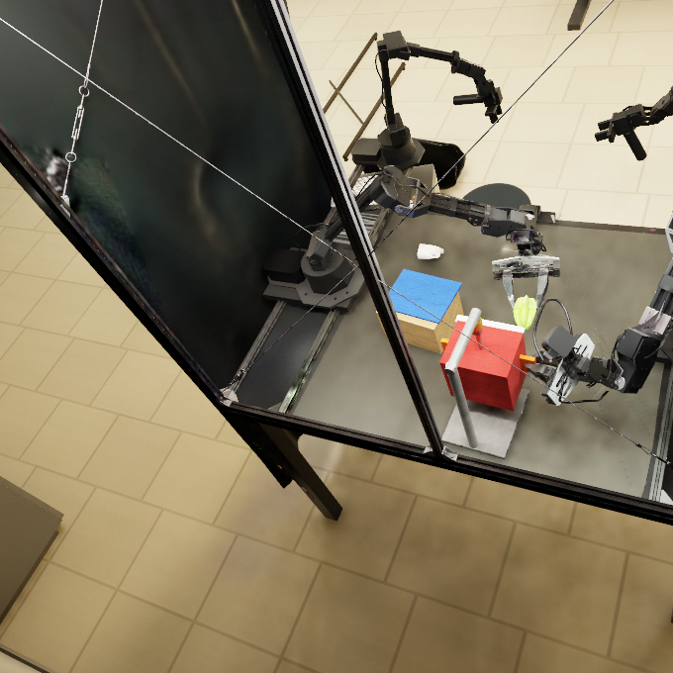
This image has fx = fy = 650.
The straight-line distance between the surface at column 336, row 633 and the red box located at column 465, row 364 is 1.15 m.
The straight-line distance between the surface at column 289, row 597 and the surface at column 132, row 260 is 1.28 m.
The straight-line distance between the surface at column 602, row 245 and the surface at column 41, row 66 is 1.29 m.
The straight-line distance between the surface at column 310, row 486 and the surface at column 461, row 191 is 1.69 m.
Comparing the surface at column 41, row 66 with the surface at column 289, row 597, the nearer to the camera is the surface at column 41, row 66.
